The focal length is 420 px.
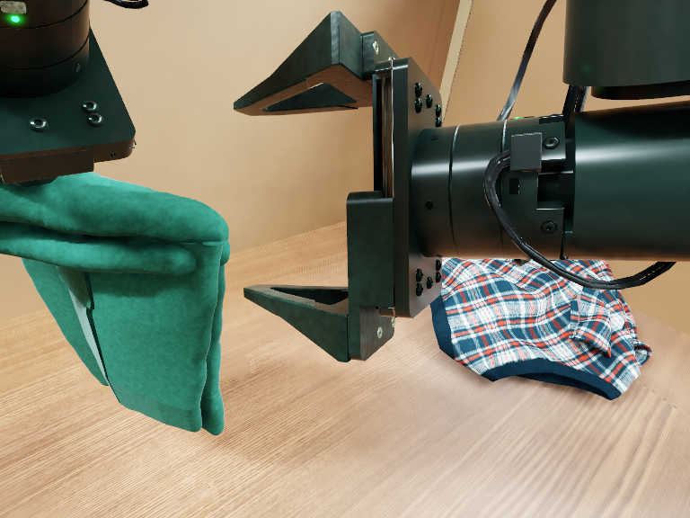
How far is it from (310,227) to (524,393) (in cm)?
49.7

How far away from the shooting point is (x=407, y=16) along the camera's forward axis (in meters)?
0.777

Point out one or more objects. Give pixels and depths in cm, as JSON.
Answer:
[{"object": "green cloth", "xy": [141, 306], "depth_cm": 29.4}]

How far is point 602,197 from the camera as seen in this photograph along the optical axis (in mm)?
140

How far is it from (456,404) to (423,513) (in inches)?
5.97

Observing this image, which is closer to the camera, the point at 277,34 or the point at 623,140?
the point at 623,140

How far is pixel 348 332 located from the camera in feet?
0.578

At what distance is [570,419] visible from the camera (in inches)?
20.98

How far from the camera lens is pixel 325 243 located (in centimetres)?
83.6

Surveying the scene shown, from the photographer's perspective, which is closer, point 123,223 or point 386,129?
point 386,129

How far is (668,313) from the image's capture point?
736 millimetres

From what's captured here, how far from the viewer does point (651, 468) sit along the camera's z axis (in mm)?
487

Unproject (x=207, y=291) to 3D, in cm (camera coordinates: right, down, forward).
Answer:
(-9.1, 2.2, 28.2)

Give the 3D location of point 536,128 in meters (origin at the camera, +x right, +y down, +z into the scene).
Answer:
(0.070, -0.048, 0.154)

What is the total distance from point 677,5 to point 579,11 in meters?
0.026

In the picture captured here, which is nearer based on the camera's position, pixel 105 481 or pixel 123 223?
pixel 123 223

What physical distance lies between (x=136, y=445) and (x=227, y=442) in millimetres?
91

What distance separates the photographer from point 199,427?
0.352 meters
